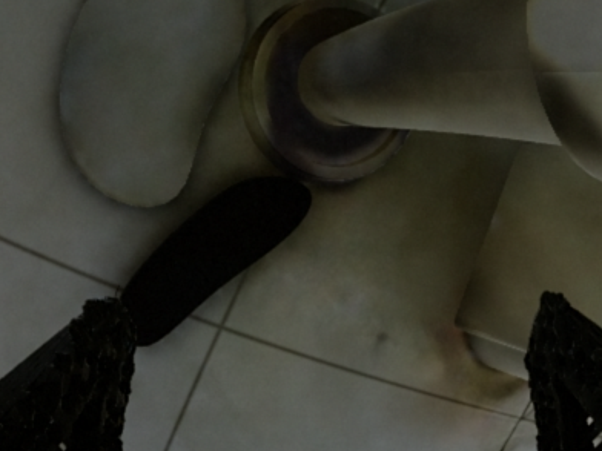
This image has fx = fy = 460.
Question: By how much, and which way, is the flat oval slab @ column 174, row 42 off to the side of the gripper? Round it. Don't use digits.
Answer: left by seven centimetres

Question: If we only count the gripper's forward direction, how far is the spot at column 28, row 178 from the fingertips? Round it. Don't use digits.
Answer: eleven centimetres

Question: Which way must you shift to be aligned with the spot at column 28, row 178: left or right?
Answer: left

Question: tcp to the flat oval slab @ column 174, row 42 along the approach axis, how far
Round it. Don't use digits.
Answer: fifteen centimetres

